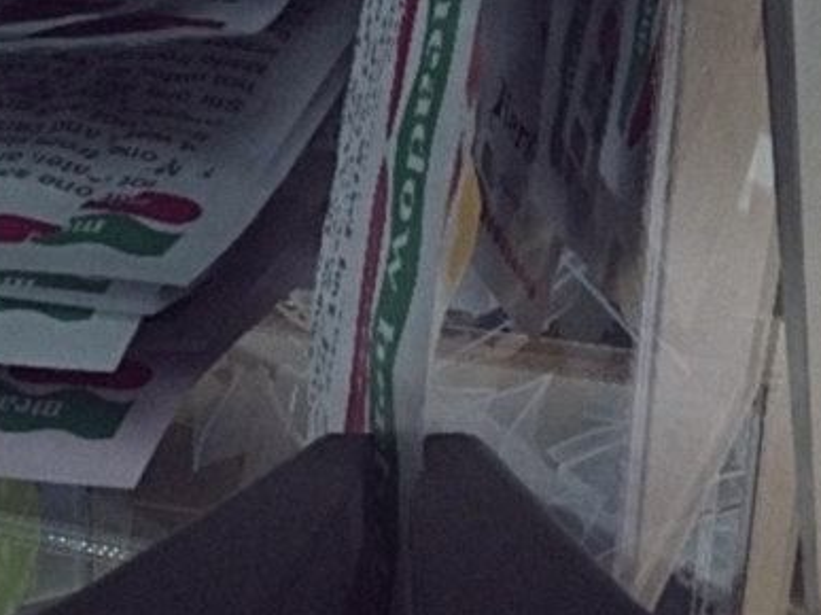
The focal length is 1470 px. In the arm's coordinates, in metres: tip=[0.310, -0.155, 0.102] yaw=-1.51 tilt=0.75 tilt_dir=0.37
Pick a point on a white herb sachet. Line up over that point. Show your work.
White herb sachet: pixel (147, 225)
Spot straight below the gripper: (614, 596)
Offset right in the picture ≈ -0.054 m
Offset up in the picture ≈ 0.043 m
Picture right, in the arm's axes = (cos(yaw), sin(yaw)) = (cos(-1.51), sin(-1.51)) = (0.061, -0.998)
Picture up, in the arm's axes = (-sin(yaw), cos(yaw)) = (0.998, 0.061)
Move = offset right × picture right + offset up × picture up = -0.054 × (0.061, -0.998) + 0.043 × (0.998, 0.061) = (0.040, 0.057) m
Target = tip + move = (0.310, -0.155) + (0.040, 0.057) = (0.350, -0.098) m
Length of the move = √(0.040² + 0.057²) = 0.070 m
Lined up before the move (within 0.02 m)? 0.070 ≥ 0.02, so no
